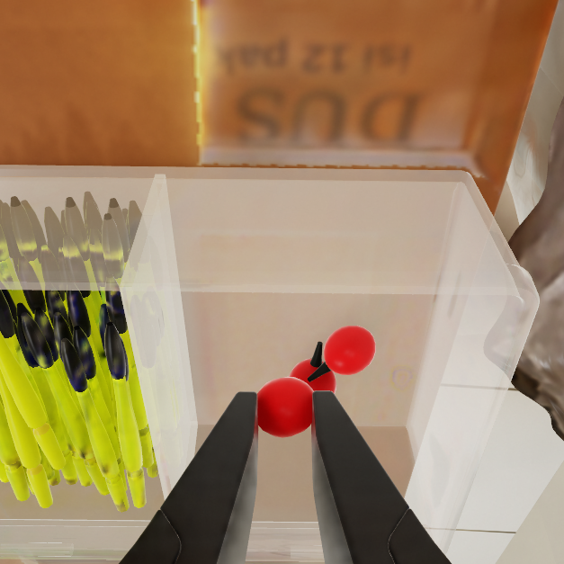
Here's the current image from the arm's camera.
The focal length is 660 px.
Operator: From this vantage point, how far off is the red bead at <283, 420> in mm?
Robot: 127
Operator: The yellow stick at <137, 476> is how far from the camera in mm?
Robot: 151
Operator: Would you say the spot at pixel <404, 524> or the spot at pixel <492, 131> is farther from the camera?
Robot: spot at pixel <492, 131>
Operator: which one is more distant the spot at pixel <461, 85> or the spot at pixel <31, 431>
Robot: spot at pixel <31, 431>
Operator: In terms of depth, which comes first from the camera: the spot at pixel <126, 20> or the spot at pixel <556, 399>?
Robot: spot at pixel <126, 20>
